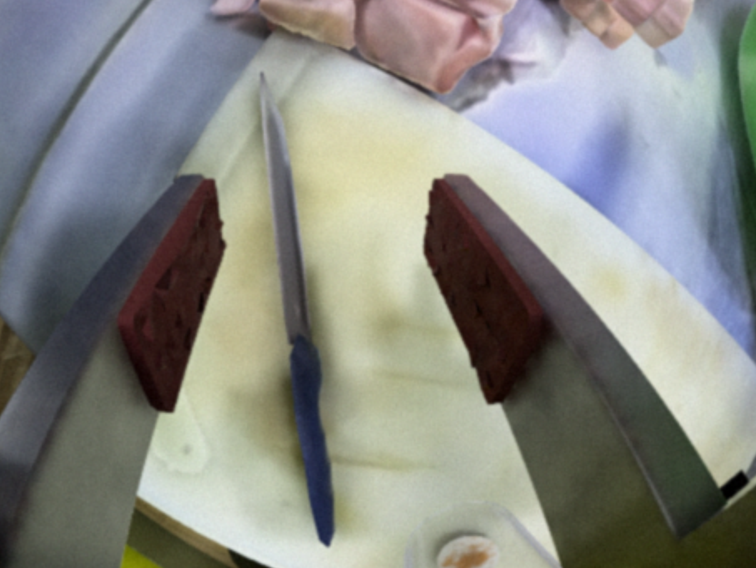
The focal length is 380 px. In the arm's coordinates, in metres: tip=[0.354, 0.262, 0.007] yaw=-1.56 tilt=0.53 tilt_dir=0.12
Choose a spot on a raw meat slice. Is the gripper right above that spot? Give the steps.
Raw meat slice: at (633, 4)
Where the gripper would land: (332, 227)
Offset right in the image ≈ 0.144 m
Offset up in the image ≈ 0.104 m
Image right, in the arm's axes = (cos(yaw), sin(yaw)) = (cos(-1.56), sin(-1.56)) = (0.011, -1.000)
Image up, in the arm's axes = (-sin(yaw), cos(yaw)) = (1.000, 0.011)
Move = offset right · image right + offset up · image up = 0.144 · (0.011, -1.000) + 0.104 · (1.000, 0.011) = (0.106, -0.143) m
New position = tip + move = (0.354, 0.262) + (0.106, -0.143) = (0.460, 0.119) m
Distance to move = √(0.106² + (-0.143)²) = 0.178 m
Lined up (within 0.02 m)? 0.178 ≥ 0.02, so no
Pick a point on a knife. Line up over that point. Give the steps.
Knife: at (319, 478)
Where the gripper would land: (332, 227)
Offset right in the image ≈ -0.007 m
Offset up in the image ≈ -0.107 m
Image right, in the arm's axes = (cos(yaw), sin(yaw)) = (cos(-1.56), sin(-1.56)) = (0.011, -1.000)
Image up, in the arm's axes = (-sin(yaw), cos(yaw)) = (1.000, 0.011)
Move = offset right · image right + offset up · image up = -0.007 · (0.011, -1.000) + (-0.107) · (1.000, 0.011) = (-0.107, 0.006) m
New position = tip + move = (0.354, 0.262) + (-0.107, 0.006) = (0.247, 0.268) m
Distance to move = √((-0.107)² + 0.006²) = 0.107 m
Lined up before the move (within 0.02 m)? 0.107 ≥ 0.02, so no
